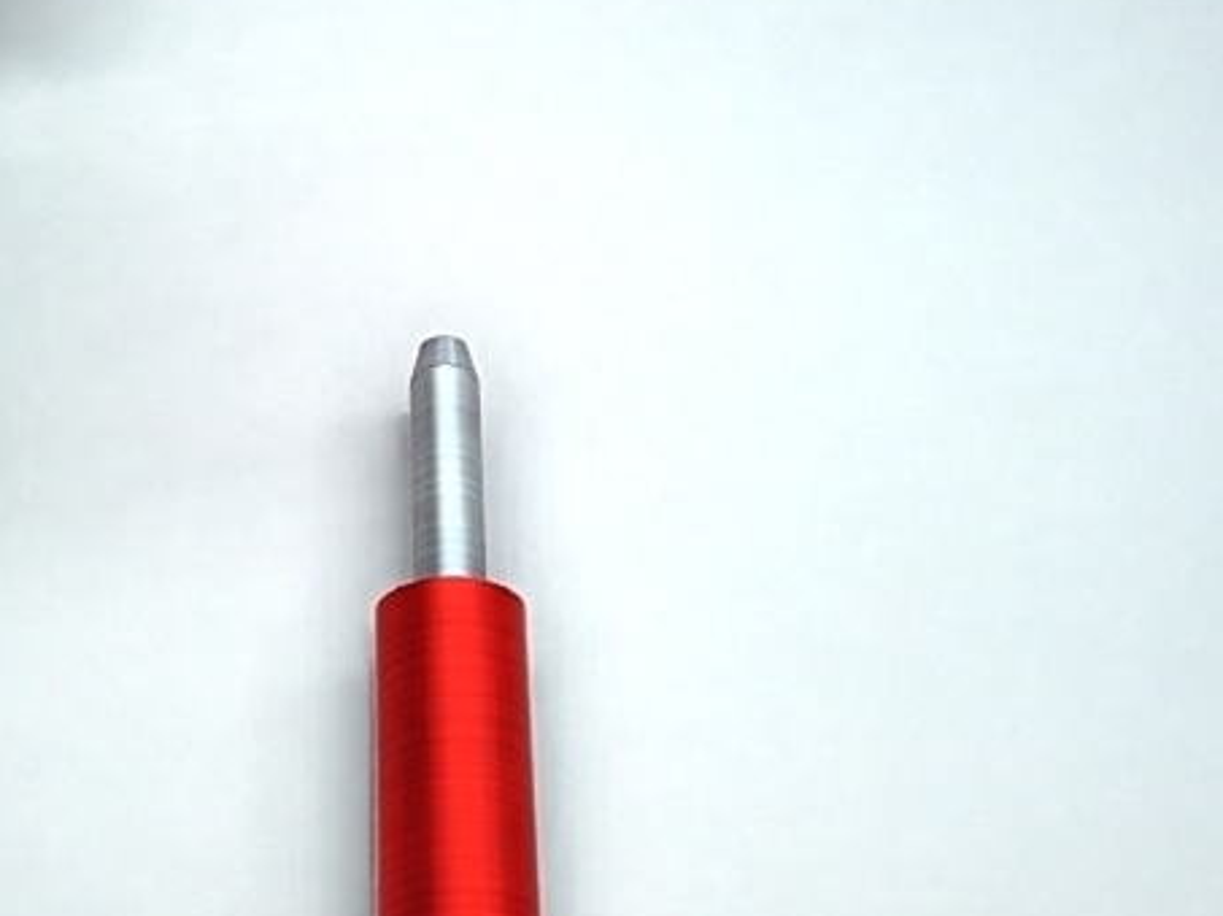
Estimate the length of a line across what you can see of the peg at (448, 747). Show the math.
Real size ≈ 1.2 cm
Edge pixels: (375, 747), (531, 747)
Apparent size = 531 − 375 = 156 px
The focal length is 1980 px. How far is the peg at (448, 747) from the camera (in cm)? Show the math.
Distance from the camera = focal length × real size ÷ apparent size = 1980 × 1.2 ÷ 156 = 15.2 cm
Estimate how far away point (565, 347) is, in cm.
17.7
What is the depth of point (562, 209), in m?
0.185
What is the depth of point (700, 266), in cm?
18.1
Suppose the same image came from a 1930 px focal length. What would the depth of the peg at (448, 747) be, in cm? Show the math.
Distance from the camera = focal length × real size ÷ apparent size = 1930 × 1.2 ÷ 156 = 14.8 cm
